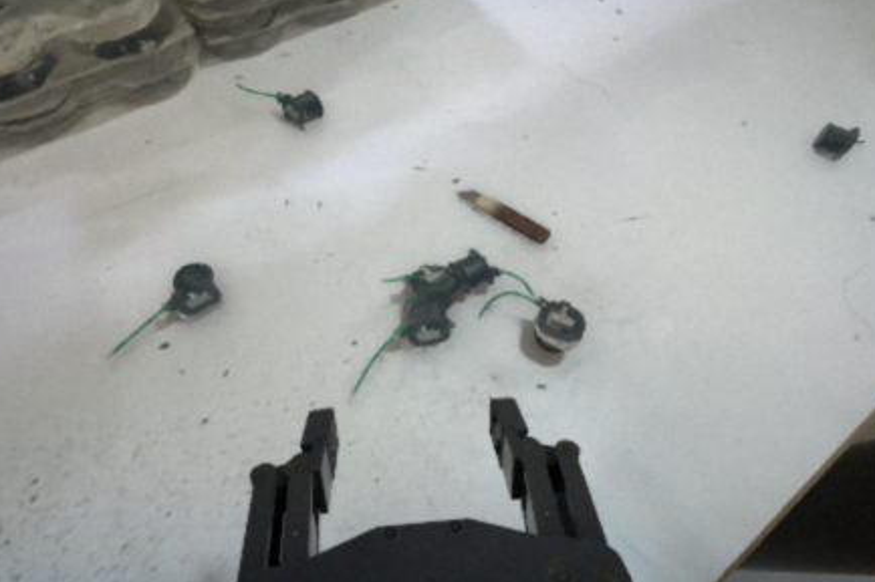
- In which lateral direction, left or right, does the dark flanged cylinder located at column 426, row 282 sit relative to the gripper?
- right
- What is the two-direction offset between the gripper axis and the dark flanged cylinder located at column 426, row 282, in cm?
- right: 2.2 centimeters, down: 3.8 centimeters
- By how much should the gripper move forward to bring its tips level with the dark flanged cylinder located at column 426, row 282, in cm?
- 20.0 centimeters
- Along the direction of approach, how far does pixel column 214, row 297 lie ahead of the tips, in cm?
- 22.2 centimeters
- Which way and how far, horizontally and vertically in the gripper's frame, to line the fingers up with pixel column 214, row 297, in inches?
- left: 6.0 inches, down: 2.2 inches
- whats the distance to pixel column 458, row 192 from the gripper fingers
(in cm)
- 31.5 centimeters
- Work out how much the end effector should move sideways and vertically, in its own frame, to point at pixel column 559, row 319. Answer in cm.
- right: 12.0 centimeters, down: 5.6 centimeters
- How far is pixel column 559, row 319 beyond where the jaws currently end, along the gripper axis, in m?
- 0.166 meters
